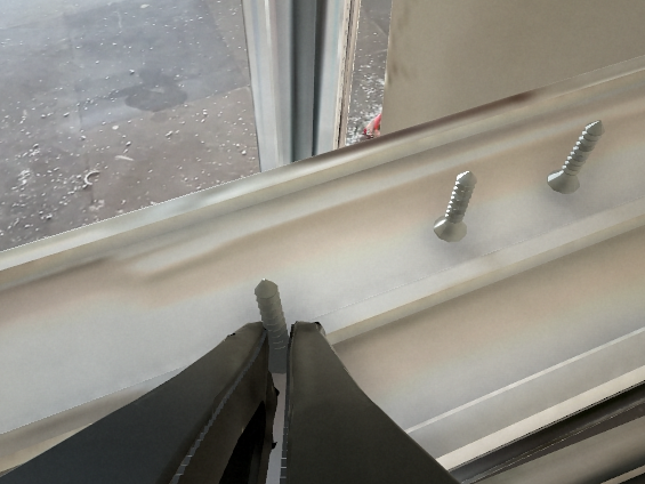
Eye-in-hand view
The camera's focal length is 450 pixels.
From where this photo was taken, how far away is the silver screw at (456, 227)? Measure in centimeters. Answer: That's 10.0 cm.
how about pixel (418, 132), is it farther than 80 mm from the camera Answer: Yep
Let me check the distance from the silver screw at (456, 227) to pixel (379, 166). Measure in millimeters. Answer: My estimate is 30 mm.
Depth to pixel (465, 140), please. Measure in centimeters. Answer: Roughly 12.4 cm from the viewpoint.
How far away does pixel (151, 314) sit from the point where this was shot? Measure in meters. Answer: The camera is 0.097 m from pixel (151, 314).
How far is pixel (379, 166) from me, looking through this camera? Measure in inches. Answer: 4.7 in, roughly.
